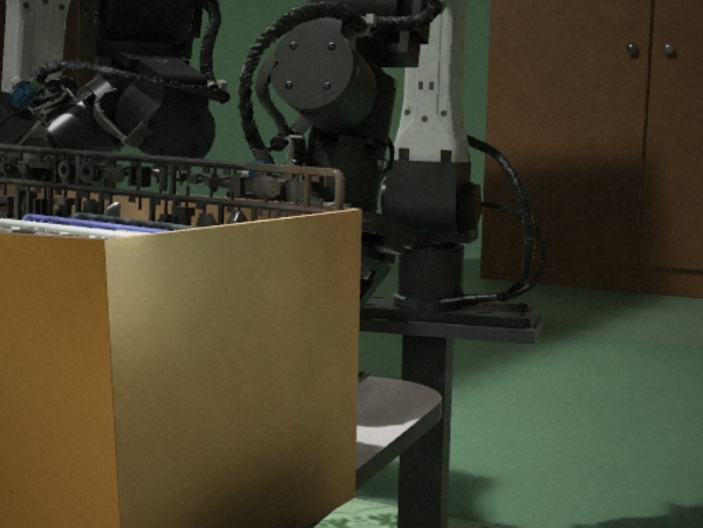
<question>Work out how much farther the point at (194, 79) lies from the camera than the dark grey runner seen at (272, 187) does. Give it in m. No need to be exact. Just the number.</question>
<answer>0.20</answer>
<question>Work out how much farther the point at (427, 356) lies from the camera than the point at (84, 110) does. Give it in m. No need to be exact. Just the number.</question>
<answer>0.20</answer>
<question>Work out how much farther the point at (28, 140) lies from the camera than the point at (223, 491) does. Give it in m. No need to be exact. Just the number.</question>
<answer>0.32</answer>
<question>For this image, determine the depth of the point at (35, 3). Give it in m. No need to be exact. Just the number.</question>
<answer>1.09</answer>
<question>Determine the distance from the point at (35, 3) to the dark grey runner seen at (272, 187). Give it in m. No need to be exact. Just the number.</question>
<answer>0.55</answer>
<question>What's the camera depth reading for the point at (320, 215)? Give it in m. No need to be exact. Just the number.</question>
<answer>0.59</answer>
<question>What is the true 3D distance from the point at (28, 140) to the point at (84, 110)? Give it in m. No need to be exact. Just the number.</question>
<answer>0.06</answer>
